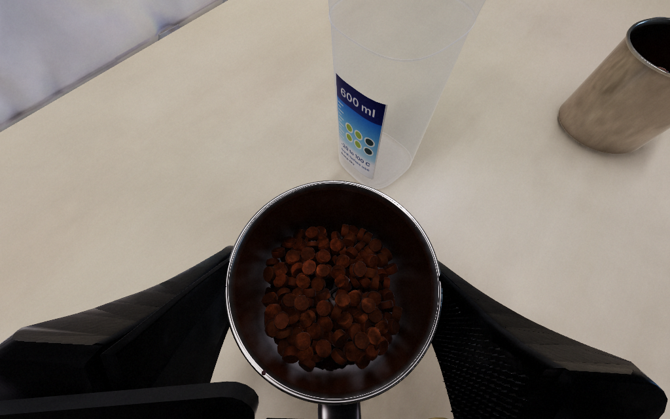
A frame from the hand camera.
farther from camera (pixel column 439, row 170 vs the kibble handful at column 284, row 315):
pixel column 439, row 170
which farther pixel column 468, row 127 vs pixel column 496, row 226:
pixel column 468, row 127
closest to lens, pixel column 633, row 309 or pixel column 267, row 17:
pixel column 633, row 309
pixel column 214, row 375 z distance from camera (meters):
0.18
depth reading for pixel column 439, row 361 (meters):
0.10
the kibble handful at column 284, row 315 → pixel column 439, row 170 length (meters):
0.20
